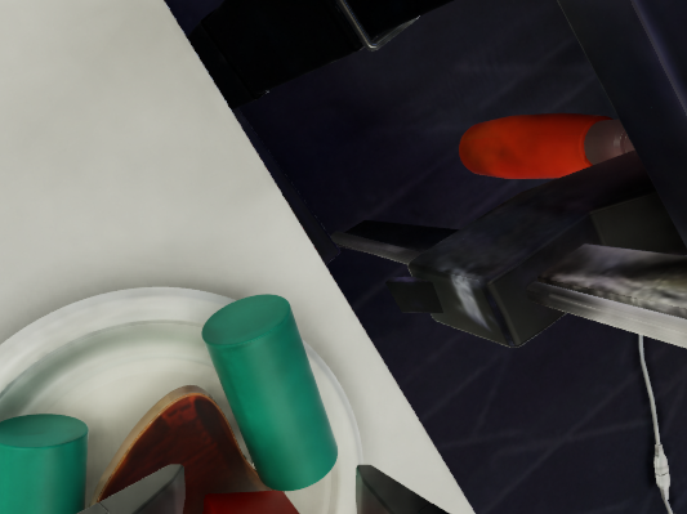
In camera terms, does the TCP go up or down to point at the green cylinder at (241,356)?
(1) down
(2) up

(2) up

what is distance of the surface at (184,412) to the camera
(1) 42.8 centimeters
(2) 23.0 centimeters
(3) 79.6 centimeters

(2) 23.0 centimeters

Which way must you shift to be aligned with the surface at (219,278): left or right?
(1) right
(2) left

(2) left

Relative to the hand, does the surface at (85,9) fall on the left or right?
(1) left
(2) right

(1) left

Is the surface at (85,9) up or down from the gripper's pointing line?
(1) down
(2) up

(2) up

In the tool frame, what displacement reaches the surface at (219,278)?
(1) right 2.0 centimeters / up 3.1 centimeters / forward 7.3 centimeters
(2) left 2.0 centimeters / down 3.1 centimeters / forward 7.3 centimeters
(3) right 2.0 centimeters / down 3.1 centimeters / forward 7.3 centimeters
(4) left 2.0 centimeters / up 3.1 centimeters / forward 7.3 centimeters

(4) left 2.0 centimeters / up 3.1 centimeters / forward 7.3 centimeters

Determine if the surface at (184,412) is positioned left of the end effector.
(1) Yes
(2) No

(1) Yes

